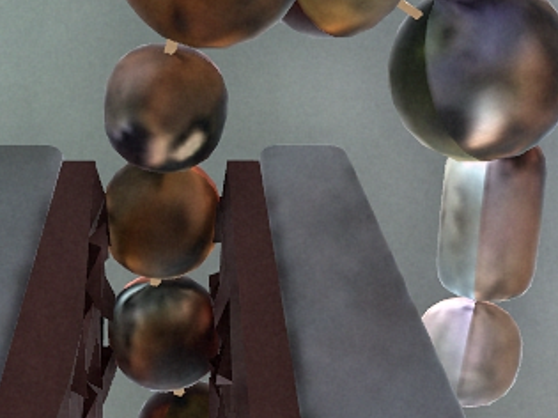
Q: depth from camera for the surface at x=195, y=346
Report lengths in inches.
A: 2.8 inches
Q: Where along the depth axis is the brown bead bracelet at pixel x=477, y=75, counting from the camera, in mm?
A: 70 millimetres
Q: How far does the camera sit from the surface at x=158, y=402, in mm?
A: 76 millimetres
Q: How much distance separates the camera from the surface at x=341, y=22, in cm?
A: 6.6 centimetres
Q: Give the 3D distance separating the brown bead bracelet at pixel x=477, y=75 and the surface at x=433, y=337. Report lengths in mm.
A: 19 millimetres
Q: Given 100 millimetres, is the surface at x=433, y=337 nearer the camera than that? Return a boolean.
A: True
